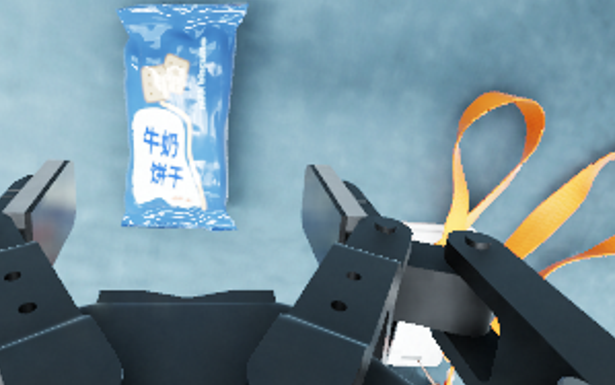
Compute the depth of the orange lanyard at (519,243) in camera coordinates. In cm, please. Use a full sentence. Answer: The distance from the camera to the orange lanyard at (519,243) is 31.1 cm.
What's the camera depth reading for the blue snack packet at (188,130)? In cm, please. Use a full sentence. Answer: The blue snack packet at (188,130) has a depth from the camera of 20.8 cm.
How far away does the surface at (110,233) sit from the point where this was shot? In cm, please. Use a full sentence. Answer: Relative to the camera, the surface at (110,233) sits at a depth of 25.6 cm.
